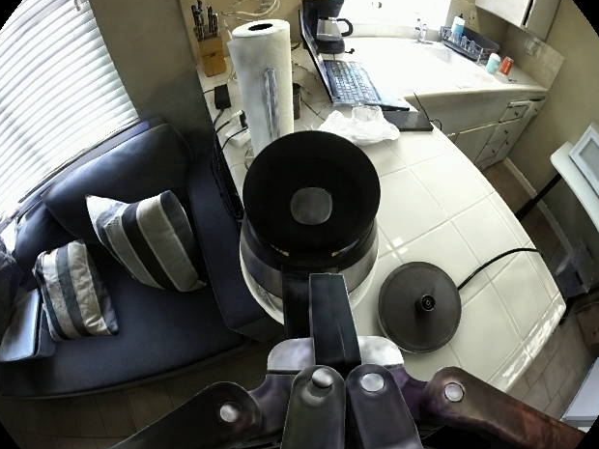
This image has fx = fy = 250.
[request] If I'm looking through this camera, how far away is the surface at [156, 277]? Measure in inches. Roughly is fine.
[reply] 29
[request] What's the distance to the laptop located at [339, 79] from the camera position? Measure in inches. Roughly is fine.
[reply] 27
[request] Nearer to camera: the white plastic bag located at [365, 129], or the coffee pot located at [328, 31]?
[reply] white plastic bag
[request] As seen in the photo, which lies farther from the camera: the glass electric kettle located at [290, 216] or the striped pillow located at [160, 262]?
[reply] striped pillow
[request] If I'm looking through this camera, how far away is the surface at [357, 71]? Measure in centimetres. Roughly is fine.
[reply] 71
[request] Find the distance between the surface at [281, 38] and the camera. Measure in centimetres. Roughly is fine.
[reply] 28
